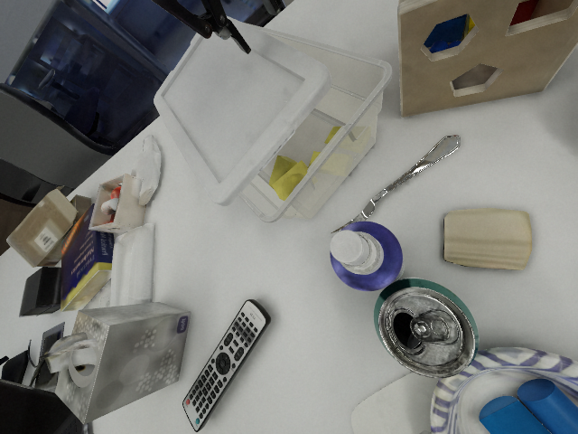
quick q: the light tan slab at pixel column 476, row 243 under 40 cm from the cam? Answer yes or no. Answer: Yes.
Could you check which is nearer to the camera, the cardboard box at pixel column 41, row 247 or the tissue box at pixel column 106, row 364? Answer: The tissue box.
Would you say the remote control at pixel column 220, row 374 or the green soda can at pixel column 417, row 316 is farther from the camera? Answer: The remote control.
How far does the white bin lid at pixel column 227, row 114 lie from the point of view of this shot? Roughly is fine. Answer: 30 cm.
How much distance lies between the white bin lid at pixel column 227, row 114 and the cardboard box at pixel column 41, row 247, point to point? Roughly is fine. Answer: 85 cm.
